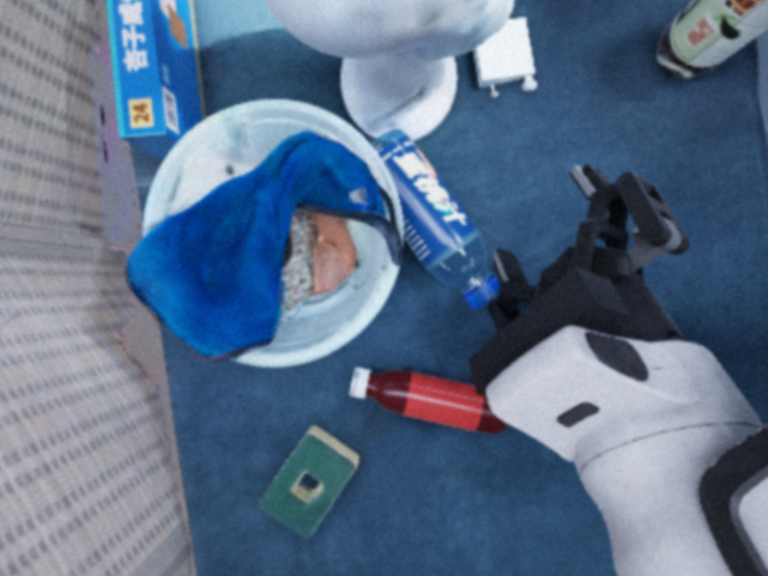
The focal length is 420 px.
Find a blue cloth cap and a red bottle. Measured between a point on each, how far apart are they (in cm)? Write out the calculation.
Blue cloth cap: at (245, 221), depth ≈ 41.7 cm
Red bottle: at (425, 404), depth ≈ 43.8 cm
Gap across the image ≈ 26.3 cm
Depth gap = 43.8 - 41.7 = 2.1 cm
Total distance = √(gap across the image² + depth gap²) = √(26.3² + 2.1²) = 26.4 cm
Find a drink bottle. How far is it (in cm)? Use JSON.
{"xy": [724, 11], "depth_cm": 35.3}
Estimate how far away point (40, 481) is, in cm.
42.8
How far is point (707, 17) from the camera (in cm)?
36.9
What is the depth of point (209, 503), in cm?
51.9
